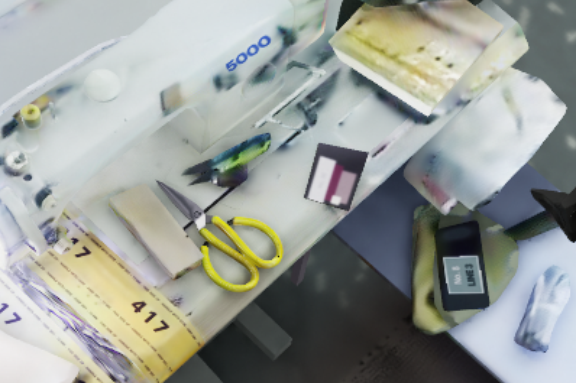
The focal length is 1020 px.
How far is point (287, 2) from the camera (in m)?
1.227
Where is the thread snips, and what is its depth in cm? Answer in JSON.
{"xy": [226, 171], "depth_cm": 135.4}
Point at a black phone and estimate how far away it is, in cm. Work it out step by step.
Position in the image: (455, 269)
Edges: (454, 225), (466, 309)
Apparent size = sqrt((466 - 454)**2 + (309 - 225)**2) = 85 px
Actual size ~ 14.2 cm
Distance from the camera = focal length * actual size / apparent size = 1020 * 14.2 / 85 = 170.4 cm
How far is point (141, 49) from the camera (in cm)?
115.7
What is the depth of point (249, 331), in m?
2.050
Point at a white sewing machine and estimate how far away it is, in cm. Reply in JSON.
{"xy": [181, 84], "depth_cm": 115.9}
